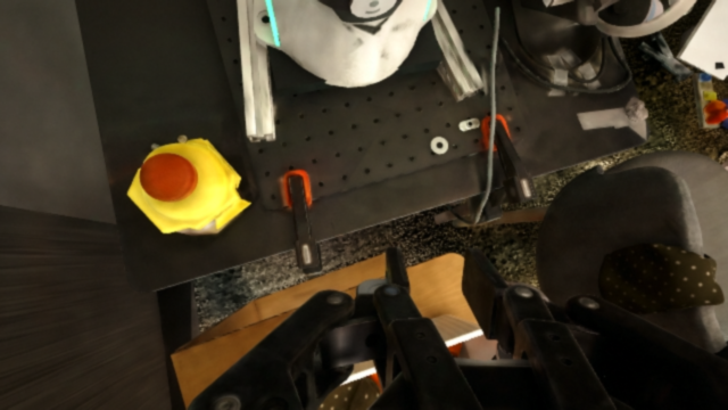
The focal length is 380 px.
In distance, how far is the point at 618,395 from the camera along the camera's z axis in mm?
113

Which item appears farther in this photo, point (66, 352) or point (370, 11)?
point (66, 352)

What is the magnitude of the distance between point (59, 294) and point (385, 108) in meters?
0.564

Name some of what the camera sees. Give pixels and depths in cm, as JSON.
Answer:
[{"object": "toy packet", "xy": [712, 107], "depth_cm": 139.0}, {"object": "dotted cloth", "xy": [683, 278], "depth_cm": 45.0}, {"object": "yellow emergency stop button", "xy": [198, 186], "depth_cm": 32.8}, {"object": "clamp", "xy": [304, 234], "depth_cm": 35.8}]

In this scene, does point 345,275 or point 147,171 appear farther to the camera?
point 345,275

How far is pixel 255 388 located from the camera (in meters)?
0.083

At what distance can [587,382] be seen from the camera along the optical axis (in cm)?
8.1

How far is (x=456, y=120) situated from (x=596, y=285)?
16.90 inches

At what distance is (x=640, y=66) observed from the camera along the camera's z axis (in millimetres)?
1434

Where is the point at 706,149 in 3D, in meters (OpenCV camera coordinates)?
(1.280, -0.206, 1.417)

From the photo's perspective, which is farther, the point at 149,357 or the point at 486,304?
the point at 149,357

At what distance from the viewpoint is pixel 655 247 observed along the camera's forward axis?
1.564ft

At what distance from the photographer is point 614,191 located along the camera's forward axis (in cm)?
62.9

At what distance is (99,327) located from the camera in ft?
2.157

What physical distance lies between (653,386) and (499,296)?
0.046 meters

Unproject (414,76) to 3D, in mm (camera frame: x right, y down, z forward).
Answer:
(56, -142, 423)

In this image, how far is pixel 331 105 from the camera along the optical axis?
409mm

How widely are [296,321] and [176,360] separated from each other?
0.504m
